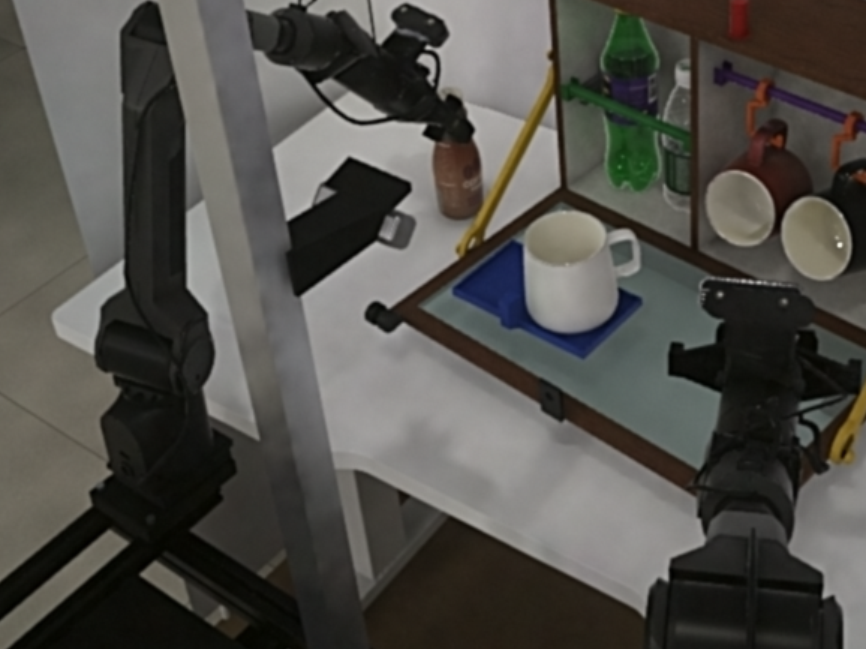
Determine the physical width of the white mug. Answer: The breadth of the white mug is about 0.4 ft.
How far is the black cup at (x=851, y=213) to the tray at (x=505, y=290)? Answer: distance from the black cup at (x=851, y=213) to the tray at (x=505, y=290) is roughly 1.2 ft
